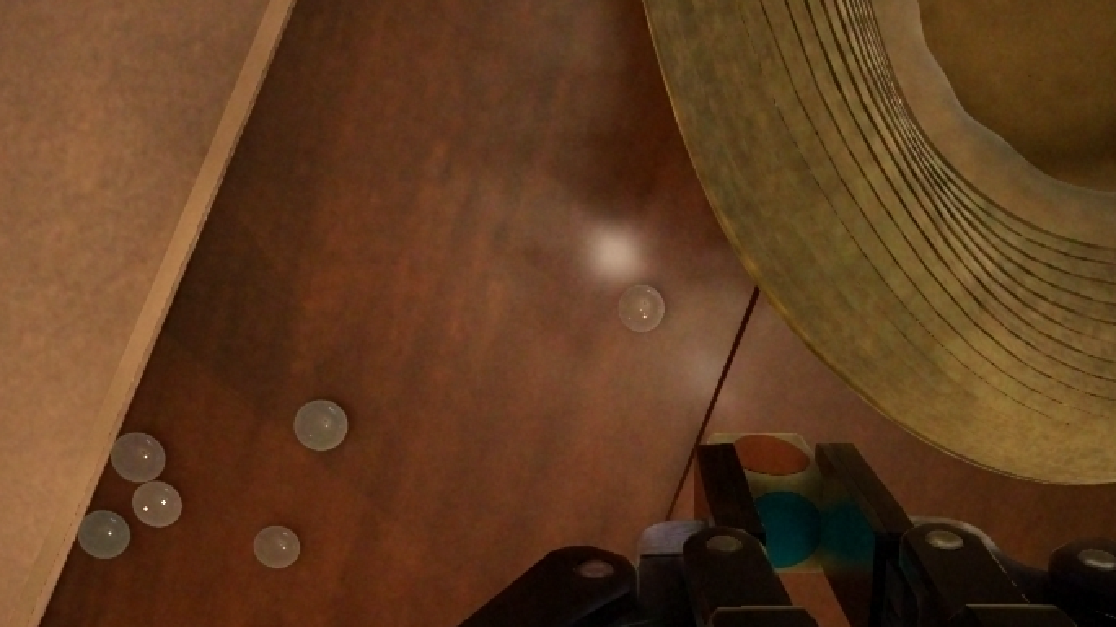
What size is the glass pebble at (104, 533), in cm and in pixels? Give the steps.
Physical size ≈ 1.9 cm
Edges: (104, 509), (104, 558)
Size in the image = 558 − 509 = 49 px
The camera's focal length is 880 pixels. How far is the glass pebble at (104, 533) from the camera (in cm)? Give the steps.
Distance = focal length × physical size ÷ size in the image = 880 × 1.9 ÷ 49 = 34.1 cm
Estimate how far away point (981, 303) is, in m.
0.190
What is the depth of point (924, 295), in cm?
18.4
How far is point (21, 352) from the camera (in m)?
0.326
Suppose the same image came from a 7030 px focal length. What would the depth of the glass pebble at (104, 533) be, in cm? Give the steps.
Distance = focal length × physical size ÷ size in the image = 7030 × 1.9 ÷ 49 = 272.6 cm
